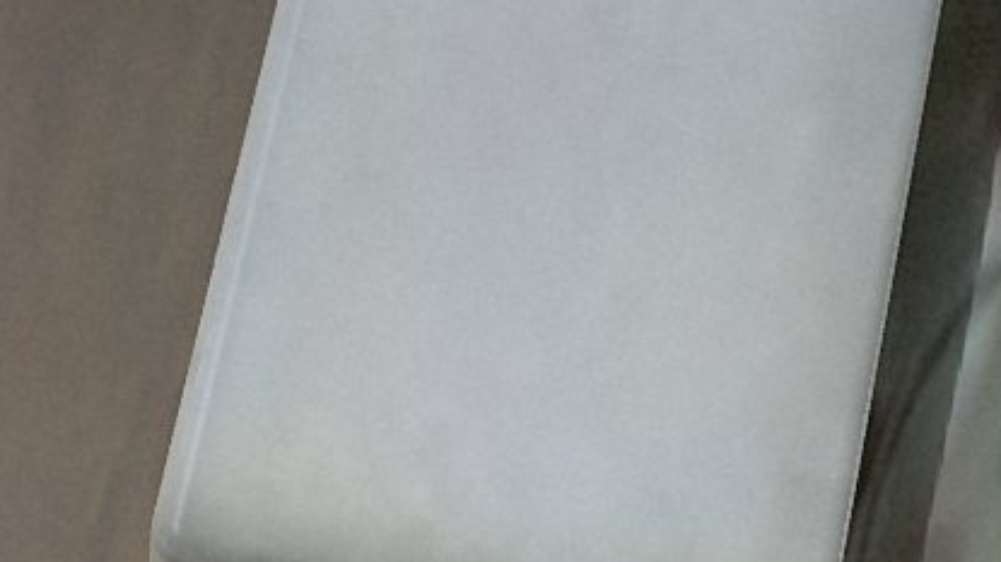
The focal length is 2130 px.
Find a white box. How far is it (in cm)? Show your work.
Pixel: (500, 341)
Edge pixels: (232, 190), (887, 307)
Size in pixels = sqrt((887 - 232)^2 + (307 - 190)^2) = 665 px
Actual size: about 6.9 cm
Distance = focal length * actual size / size in pixels = 2130 * 6.9 / 665 = 22.1 cm
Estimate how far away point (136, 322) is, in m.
0.264
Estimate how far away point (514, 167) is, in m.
0.221
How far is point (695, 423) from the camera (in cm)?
21.9
